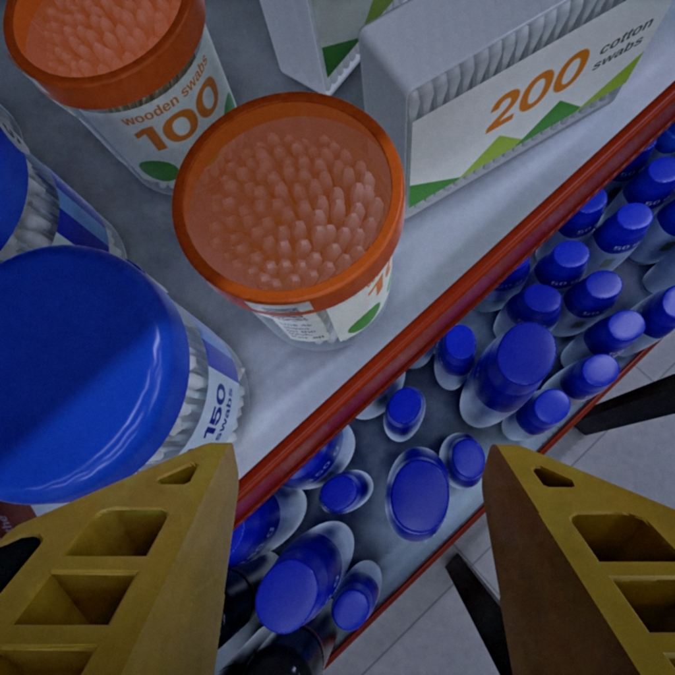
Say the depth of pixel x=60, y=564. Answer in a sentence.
From where the picture was taken, pixel x=60, y=564 is about 67 mm away.

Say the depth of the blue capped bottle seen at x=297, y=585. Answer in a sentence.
From where the picture was taken, the blue capped bottle seen at x=297, y=585 is about 324 mm away.

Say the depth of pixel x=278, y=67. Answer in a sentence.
From where the picture was taken, pixel x=278, y=67 is about 256 mm away.

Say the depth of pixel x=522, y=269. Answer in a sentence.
From where the picture was taken, pixel x=522, y=269 is about 447 mm away.

